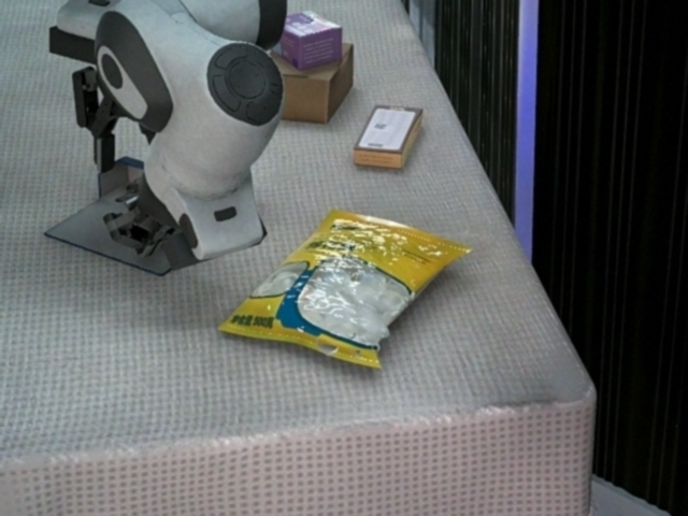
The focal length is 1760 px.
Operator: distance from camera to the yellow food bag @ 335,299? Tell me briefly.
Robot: The yellow food bag @ 335,299 is at a depth of 1.60m.
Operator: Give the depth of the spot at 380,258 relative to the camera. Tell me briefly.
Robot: Seen from the camera, the spot at 380,258 lies at a depth of 1.67m.
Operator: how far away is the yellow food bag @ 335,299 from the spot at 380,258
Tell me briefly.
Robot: Between the spot at 380,258 and the yellow food bag @ 335,299, the distance is 0.09m.
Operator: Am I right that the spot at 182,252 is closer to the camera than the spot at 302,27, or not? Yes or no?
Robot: Yes.
